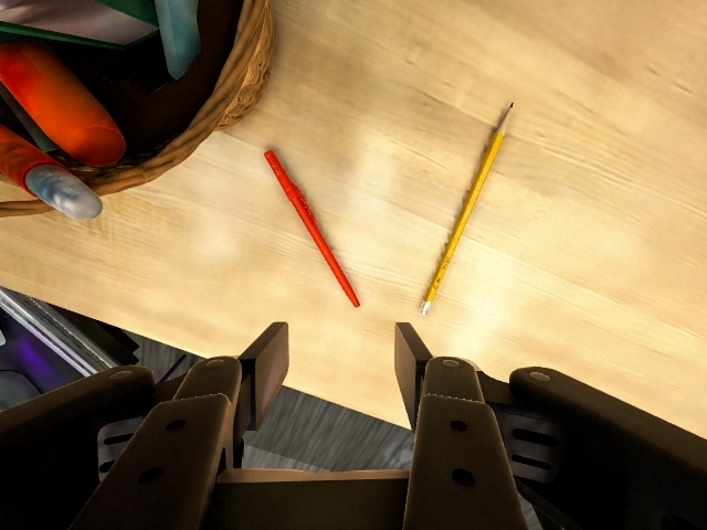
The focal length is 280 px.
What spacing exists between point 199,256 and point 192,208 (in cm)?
4.6

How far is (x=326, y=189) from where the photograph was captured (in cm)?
22.6

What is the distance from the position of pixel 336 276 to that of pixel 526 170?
0.562ft

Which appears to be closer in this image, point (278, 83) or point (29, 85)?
point (29, 85)

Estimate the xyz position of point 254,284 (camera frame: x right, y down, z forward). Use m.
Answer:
(-0.095, 0.019, 0.267)

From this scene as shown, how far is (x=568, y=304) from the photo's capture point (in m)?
0.252

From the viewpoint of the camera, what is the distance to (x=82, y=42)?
0.309 ft

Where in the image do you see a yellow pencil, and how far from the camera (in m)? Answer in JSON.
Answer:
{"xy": [487, 157], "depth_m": 0.202}

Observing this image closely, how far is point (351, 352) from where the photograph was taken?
0.292 metres

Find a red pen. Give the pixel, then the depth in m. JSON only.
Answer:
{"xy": [305, 219], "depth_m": 0.228}

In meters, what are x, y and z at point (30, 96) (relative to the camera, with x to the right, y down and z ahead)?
(-0.110, -0.057, 0.095)

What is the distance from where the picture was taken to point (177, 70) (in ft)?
0.390

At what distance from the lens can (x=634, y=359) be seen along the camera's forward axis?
271 millimetres

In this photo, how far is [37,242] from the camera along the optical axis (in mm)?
264

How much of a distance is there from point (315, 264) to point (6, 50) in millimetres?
194

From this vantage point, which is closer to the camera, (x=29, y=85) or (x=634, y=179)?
(x=29, y=85)

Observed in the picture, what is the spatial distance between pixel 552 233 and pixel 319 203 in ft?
0.631

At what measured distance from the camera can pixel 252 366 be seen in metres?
0.077
